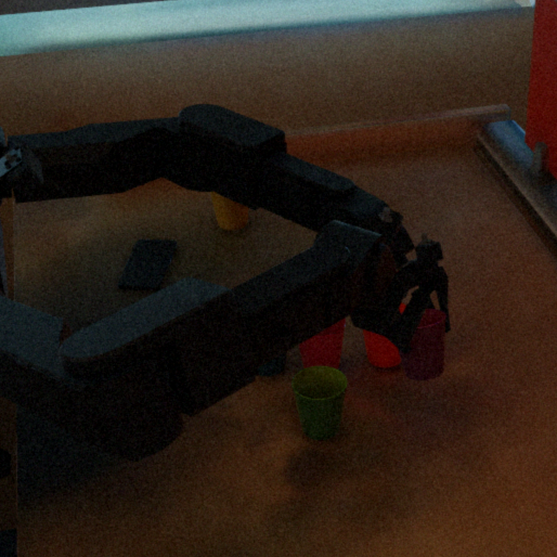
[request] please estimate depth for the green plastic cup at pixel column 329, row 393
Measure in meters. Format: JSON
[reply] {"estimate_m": 1.66}
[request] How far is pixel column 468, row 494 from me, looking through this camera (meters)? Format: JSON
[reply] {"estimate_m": 1.53}
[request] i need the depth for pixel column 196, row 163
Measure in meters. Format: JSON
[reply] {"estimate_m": 1.76}
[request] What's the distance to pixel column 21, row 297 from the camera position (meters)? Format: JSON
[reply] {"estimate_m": 2.00}
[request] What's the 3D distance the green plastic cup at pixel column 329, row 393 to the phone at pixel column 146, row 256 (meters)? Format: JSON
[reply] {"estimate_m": 0.55}
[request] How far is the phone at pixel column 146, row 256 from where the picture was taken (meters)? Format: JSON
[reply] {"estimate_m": 2.08}
